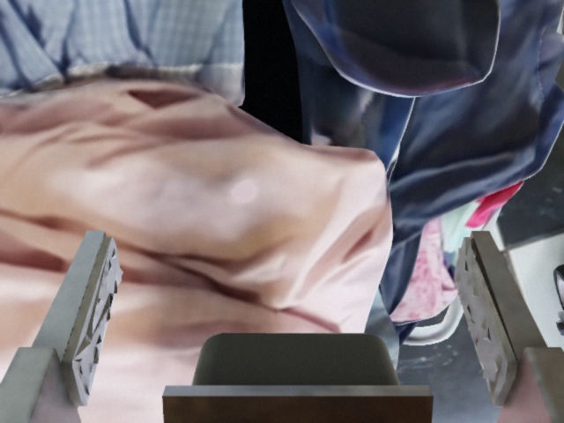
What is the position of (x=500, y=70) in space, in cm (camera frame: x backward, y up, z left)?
(-48.7, 10.9, -16.8)

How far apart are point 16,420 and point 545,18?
0.482m

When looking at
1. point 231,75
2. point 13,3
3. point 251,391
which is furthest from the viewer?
point 231,75

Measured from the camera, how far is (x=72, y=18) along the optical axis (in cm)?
31.2

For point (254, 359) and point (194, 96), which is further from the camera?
point (194, 96)

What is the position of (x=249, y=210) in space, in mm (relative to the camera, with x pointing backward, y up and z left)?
(-308, 1, 16)

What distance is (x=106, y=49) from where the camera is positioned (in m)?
0.325

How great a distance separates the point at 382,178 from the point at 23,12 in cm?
19.1

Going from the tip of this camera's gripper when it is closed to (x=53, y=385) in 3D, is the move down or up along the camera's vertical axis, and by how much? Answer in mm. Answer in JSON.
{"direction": "down", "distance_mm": 22}

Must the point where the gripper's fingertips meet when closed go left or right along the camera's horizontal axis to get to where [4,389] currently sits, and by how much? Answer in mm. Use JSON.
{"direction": "left", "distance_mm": 51}

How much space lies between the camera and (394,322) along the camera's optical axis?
1.970ft

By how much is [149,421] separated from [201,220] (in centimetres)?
15.9

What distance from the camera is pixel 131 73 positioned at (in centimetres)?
33.4

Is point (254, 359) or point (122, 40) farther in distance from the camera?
point (122, 40)

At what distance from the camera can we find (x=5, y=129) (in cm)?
31.5

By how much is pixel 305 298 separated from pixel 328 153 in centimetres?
8.0

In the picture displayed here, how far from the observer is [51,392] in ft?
0.391

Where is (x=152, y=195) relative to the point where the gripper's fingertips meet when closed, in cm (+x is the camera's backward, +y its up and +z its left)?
(-14.4, 1.9, 6.4)

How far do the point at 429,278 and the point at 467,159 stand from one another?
0.132 meters

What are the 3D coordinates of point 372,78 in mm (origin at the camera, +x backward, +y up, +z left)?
(-339, 71, -48)

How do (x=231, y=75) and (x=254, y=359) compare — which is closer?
(x=254, y=359)

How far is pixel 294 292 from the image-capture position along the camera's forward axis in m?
0.330

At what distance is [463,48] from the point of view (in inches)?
12.77

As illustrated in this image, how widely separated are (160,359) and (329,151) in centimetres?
13.2

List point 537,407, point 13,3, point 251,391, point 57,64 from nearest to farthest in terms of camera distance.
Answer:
point 251,391 < point 537,407 < point 13,3 < point 57,64

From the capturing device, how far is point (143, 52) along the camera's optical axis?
0.329 meters

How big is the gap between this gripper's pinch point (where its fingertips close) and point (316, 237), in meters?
0.159
